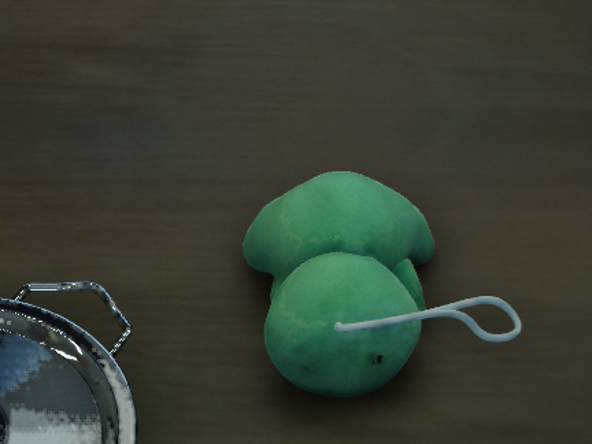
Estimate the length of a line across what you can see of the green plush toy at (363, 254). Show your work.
Real size ≈ 5.8 cm
Endpoints: (332, 171), (404, 363)
Apparent size = √((404 − 332)² + (363 − 171)²) = 205 px
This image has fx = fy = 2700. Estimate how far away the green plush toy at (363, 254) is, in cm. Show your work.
Depth = focal length × real size ÷ apparent size = 2700 × 5.8 ÷ 205 = 76.4 cm
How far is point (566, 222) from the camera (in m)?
0.76
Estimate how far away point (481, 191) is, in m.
0.78
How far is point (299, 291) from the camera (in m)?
0.71
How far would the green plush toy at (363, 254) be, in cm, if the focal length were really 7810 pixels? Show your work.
Depth = focal length × real size ÷ apparent size = 7810 × 5.8 ÷ 205 = 221.0 cm
